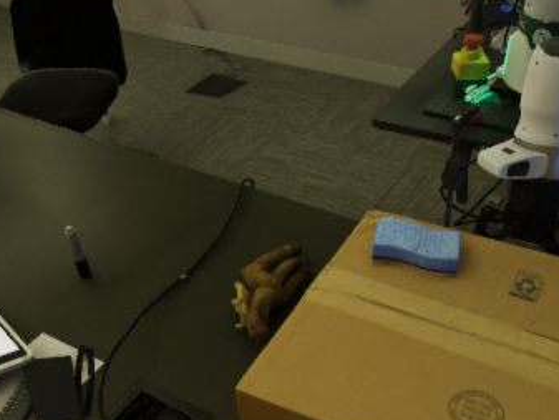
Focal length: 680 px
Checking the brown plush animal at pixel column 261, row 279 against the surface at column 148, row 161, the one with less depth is the brown plush animal at pixel column 261, row 279.
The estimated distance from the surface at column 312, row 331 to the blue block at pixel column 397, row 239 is 17 cm.
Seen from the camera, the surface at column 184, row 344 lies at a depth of 112 cm.
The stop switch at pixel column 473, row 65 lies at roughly 133 cm from the camera.
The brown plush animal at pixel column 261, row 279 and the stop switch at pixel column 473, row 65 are 60 cm apart.
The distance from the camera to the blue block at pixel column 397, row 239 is 85 cm.
